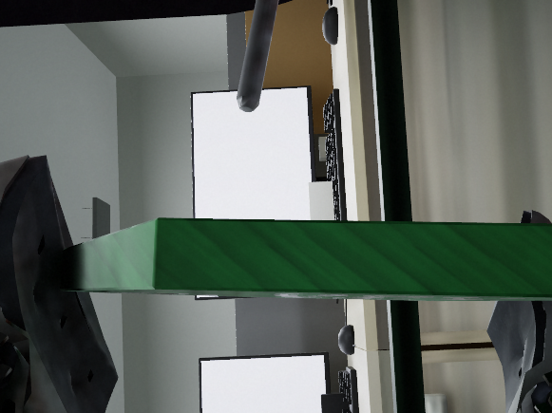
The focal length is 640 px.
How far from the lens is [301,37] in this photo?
196.0 centimetres

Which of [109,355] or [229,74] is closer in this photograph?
[109,355]

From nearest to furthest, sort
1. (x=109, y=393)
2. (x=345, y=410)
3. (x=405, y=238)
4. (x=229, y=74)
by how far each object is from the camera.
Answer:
1. (x=405, y=238)
2. (x=109, y=393)
3. (x=345, y=410)
4. (x=229, y=74)

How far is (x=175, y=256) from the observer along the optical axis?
6.2 centimetres

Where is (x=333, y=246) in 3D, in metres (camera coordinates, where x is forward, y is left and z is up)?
(0.061, -0.006, -0.004)

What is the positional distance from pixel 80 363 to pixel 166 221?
2.70 inches

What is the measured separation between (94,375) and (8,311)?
46 millimetres

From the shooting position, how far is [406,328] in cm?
99.5

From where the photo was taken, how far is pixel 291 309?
191.6cm

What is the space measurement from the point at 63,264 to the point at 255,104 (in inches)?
2.27

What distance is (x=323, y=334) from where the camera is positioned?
1.90 meters

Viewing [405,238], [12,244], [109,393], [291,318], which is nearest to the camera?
[405,238]

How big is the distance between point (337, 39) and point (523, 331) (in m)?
1.63

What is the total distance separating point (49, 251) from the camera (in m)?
0.10

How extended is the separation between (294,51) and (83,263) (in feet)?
6.32

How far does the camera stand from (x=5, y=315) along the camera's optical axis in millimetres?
84

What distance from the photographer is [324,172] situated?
6.530ft

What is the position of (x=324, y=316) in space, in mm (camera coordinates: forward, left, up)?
(1908, -146, -331)

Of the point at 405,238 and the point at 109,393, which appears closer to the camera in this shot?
the point at 405,238

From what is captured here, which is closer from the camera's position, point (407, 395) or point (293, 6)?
point (407, 395)

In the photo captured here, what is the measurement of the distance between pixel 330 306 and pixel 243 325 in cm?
26.6

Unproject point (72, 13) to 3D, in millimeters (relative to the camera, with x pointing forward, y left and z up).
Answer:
(1028, 326, 309)

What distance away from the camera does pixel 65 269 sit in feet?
0.34
